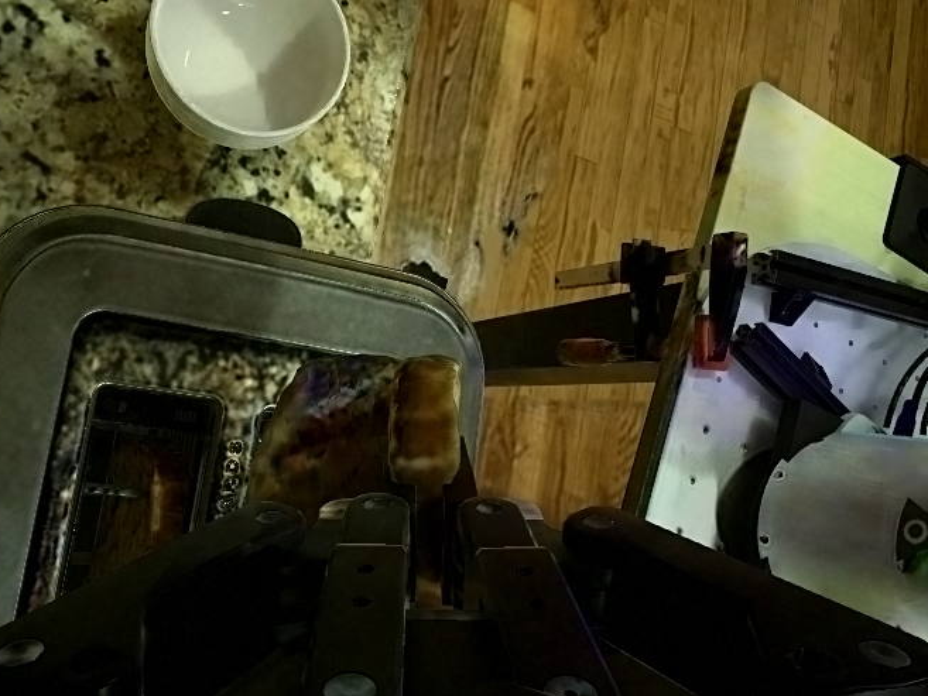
The lateral correction needed for the white bowl at (x=267, y=31) is to the left.
The remaining forward travel before the fingers are even with the white bowl at (x=267, y=31) is 327 mm.
